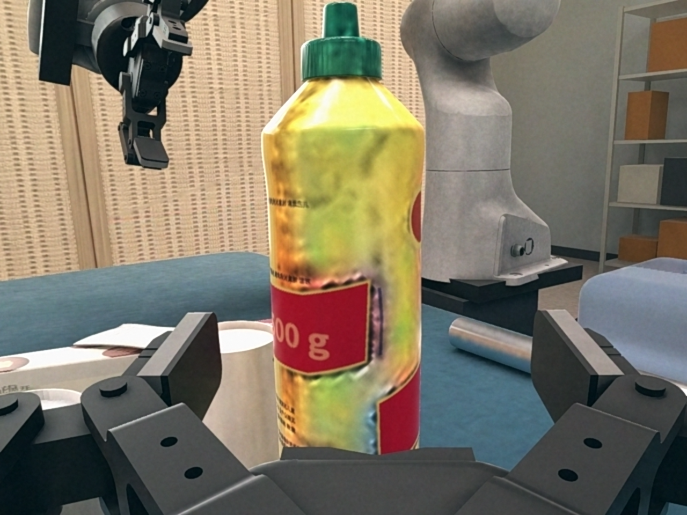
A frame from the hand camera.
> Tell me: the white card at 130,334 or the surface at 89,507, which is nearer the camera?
The surface at 89,507 is in front.
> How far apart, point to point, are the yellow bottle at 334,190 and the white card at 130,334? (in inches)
Looks like 11.9 inches.
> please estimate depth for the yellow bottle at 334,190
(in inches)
Approximately 7.2 inches.
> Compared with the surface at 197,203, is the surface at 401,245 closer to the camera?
yes
